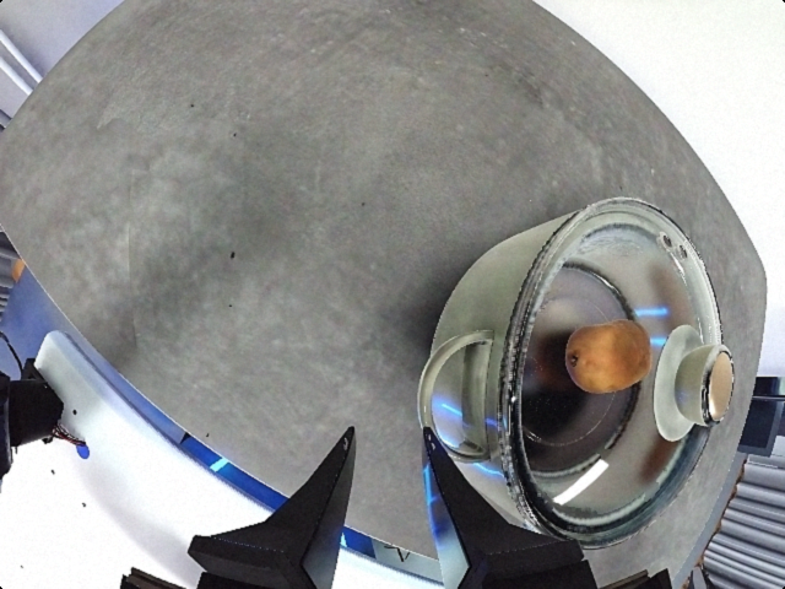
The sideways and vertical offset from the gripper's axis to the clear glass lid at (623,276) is 12.5 cm to the right and 6.0 cm up.
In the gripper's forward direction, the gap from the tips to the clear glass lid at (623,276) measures 4.0 cm.
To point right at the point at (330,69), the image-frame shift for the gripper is up.
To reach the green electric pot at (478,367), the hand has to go right.
